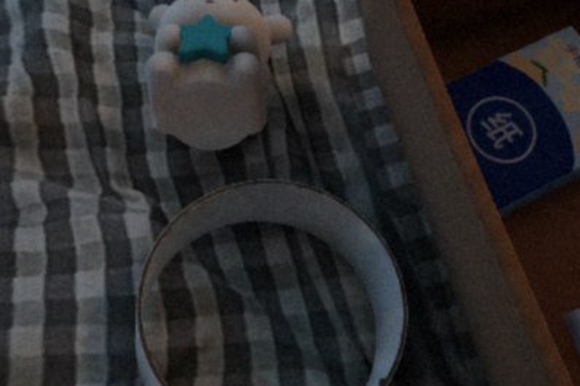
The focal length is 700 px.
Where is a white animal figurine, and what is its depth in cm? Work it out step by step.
Position in the image: (187, 70)
Opposite edges: (154, 52), (269, 86)
Apparent size = sqrt((269 - 154)**2 + (86 - 52)**2) = 120 px
Real size ~ 4.5 cm
Depth = focal length * real size / apparent size = 700 * 4.5 / 120 = 26.2 cm
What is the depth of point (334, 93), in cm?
30.7
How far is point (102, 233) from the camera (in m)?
0.252
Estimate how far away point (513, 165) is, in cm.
26.4
